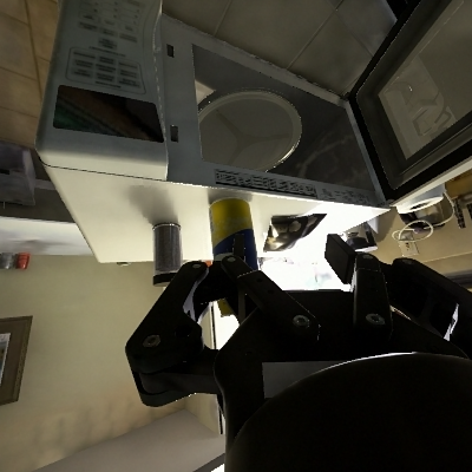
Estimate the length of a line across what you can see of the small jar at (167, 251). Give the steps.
True size ≈ 7.6 cm
Edge pixels: (166, 222), (168, 272)
Size in the image = sqrt((168 - 166)^2 + (272 - 222)^2) = 50 px
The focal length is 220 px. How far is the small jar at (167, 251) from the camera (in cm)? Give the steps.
Depth = focal length * true size / size in the image = 220 * 7.6 / 50 = 33.4 cm
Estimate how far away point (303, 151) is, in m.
0.621
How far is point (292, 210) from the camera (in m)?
0.362
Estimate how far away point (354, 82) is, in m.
0.496
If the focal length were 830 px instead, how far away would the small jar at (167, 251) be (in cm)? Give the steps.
Depth = focal length * true size / size in the image = 830 * 7.6 / 50 = 126.2 cm
